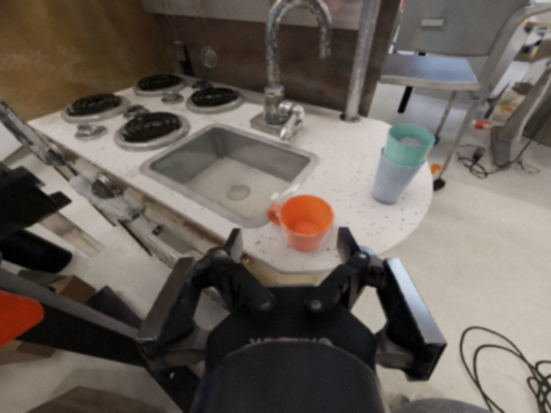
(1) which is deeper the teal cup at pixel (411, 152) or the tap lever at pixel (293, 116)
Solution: tap lever
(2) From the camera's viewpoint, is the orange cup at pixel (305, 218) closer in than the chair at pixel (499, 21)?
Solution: Yes
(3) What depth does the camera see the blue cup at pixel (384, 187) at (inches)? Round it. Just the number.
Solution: 10
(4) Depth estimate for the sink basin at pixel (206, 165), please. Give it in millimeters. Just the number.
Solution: 460
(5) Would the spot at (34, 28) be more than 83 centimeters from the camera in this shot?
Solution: No
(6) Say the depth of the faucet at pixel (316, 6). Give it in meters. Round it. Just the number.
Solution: 0.29
